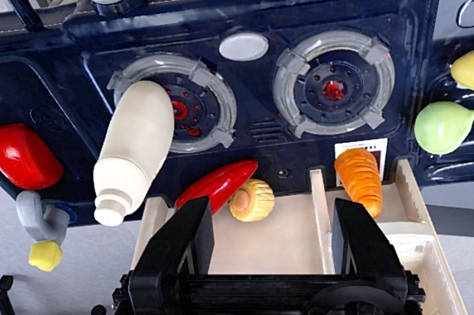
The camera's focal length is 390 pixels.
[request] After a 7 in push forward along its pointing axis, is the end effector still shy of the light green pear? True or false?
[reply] False
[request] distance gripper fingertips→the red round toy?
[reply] 9.5 in
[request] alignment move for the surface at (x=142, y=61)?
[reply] Left by 3.3 in / up by 1.7 in
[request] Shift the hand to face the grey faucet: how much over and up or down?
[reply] Left by 7.4 in / down by 3.9 in
